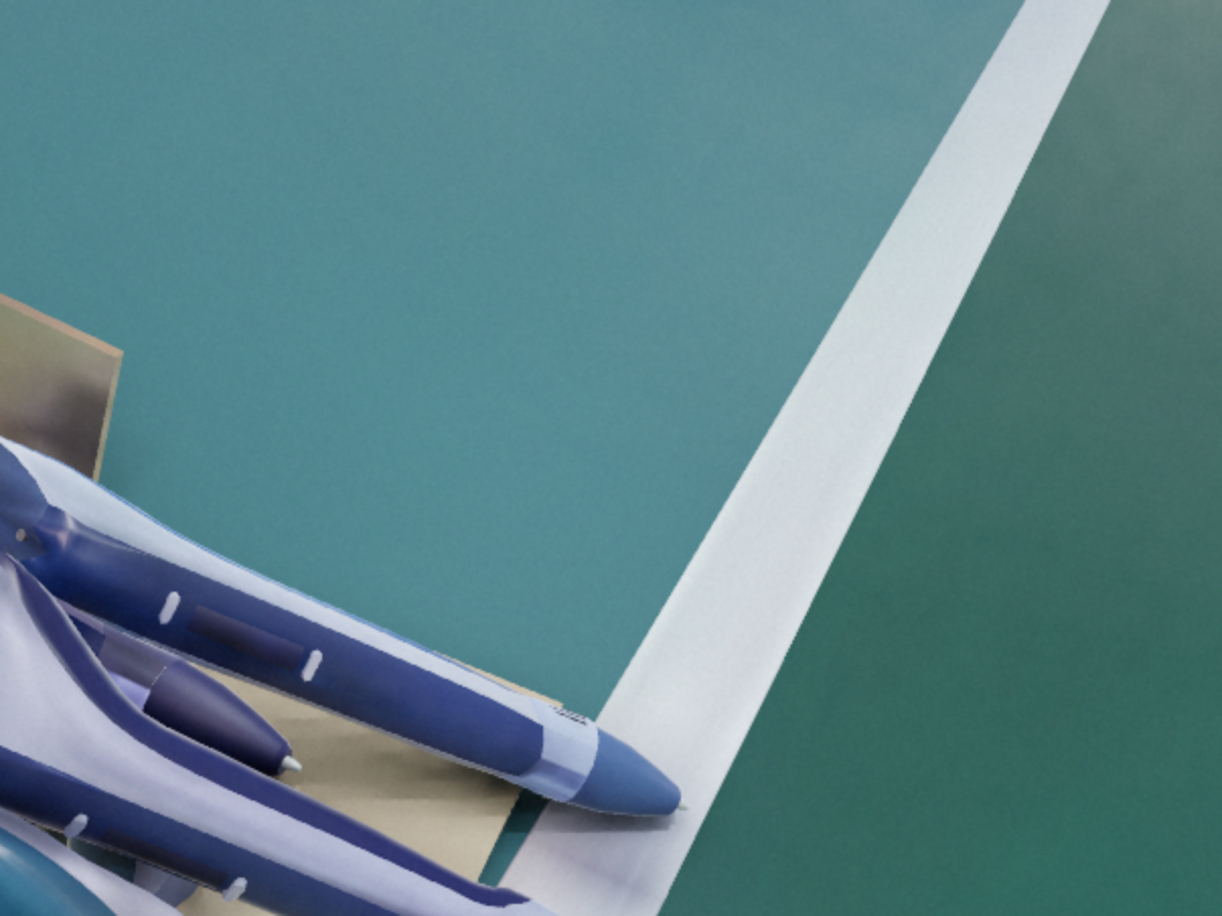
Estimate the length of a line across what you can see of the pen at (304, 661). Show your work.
Actual size ≈ 2.4 cm
Edges: (287, 697), (332, 606)
Size in the image = √((332 - 287)² + (697 - 606)²) = 102 px
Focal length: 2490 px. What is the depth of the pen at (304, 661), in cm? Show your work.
Depth = focal length · actual size / size in the image = 2490 · 2.4 / 102 = 58.6 cm
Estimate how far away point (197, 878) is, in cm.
48.9
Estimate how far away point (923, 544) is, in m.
0.752
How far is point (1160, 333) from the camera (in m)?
0.926
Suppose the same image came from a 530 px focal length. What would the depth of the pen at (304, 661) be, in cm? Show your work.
Depth = focal length · actual size / size in the image = 530 · 2.4 / 102 = 12.5 cm
